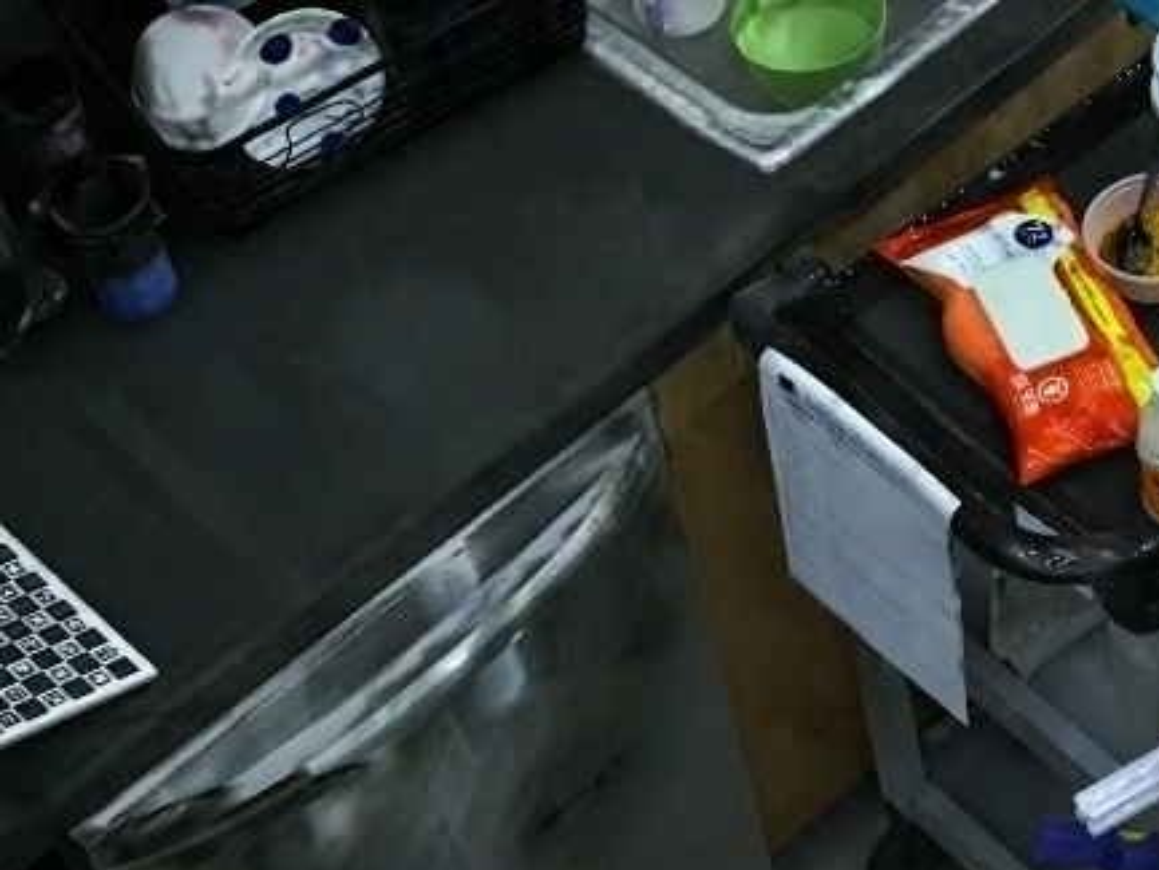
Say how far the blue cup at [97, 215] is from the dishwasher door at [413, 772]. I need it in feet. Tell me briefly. About 1.7 ft.
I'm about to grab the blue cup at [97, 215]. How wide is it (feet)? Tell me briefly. About 0.3 ft.
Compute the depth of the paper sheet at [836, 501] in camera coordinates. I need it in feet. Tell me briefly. Roughly 10.1 ft from the viewpoint.
